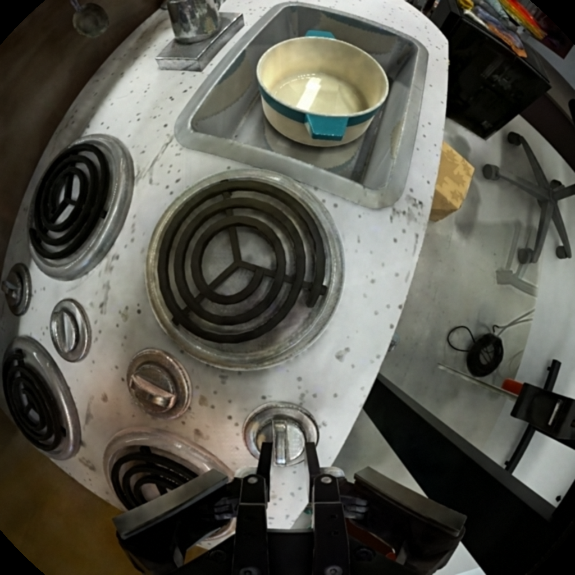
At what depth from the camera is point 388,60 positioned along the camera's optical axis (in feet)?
0.707

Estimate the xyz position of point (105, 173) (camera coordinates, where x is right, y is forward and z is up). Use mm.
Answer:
(-137, 148, 85)

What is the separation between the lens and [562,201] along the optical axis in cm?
76.9

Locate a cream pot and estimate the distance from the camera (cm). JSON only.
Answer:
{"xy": [312, 83], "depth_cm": 23.5}

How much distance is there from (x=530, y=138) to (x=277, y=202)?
161.9 centimetres

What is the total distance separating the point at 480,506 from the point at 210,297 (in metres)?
0.324

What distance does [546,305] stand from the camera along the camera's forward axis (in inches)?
29.53

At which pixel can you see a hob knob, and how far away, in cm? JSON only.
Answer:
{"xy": [67, 328], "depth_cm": 15.1}

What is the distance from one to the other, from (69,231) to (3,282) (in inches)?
4.77

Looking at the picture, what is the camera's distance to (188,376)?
0.163 meters

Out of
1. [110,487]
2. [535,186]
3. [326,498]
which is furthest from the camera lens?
[535,186]

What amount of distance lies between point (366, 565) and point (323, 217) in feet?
0.568

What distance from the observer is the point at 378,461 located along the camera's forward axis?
72.3 cm

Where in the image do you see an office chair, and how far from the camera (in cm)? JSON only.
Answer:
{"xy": [544, 196], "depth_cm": 63.0}

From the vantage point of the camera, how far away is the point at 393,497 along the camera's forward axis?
0.075 m

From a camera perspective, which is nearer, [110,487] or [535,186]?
[110,487]

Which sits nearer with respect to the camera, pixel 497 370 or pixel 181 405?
pixel 181 405

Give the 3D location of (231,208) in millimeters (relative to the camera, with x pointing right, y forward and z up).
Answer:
(-35, 153, 49)

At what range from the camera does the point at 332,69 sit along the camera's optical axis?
222 millimetres

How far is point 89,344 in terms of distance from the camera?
0.526ft
